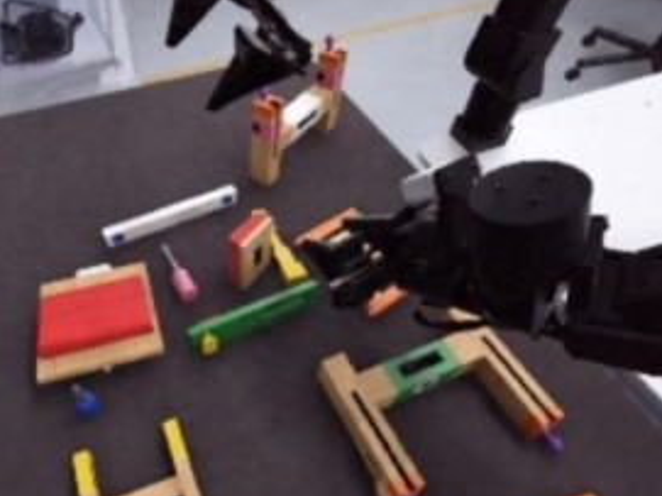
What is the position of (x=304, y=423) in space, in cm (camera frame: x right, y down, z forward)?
(-2.8, 16.3, 41.9)

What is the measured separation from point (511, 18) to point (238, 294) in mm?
418

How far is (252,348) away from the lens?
46.0 cm

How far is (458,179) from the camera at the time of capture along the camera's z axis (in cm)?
35.6

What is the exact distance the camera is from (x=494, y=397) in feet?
1.547

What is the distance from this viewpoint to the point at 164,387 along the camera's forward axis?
41.5 cm

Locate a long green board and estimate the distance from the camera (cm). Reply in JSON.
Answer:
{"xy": [250, 318], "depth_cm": 45.1}

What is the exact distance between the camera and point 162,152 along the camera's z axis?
2.089 ft

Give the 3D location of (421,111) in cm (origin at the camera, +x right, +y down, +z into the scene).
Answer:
(34.8, -57.6, 216.1)

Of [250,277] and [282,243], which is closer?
[250,277]

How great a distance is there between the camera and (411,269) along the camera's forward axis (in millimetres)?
379

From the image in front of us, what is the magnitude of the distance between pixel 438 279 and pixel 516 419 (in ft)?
0.596

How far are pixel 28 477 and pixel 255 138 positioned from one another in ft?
1.443

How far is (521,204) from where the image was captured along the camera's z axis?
296 mm

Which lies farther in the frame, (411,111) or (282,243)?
(411,111)

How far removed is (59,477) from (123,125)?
0.508m

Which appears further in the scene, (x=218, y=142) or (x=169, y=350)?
(x=218, y=142)

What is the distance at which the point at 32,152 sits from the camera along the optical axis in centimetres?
60.0
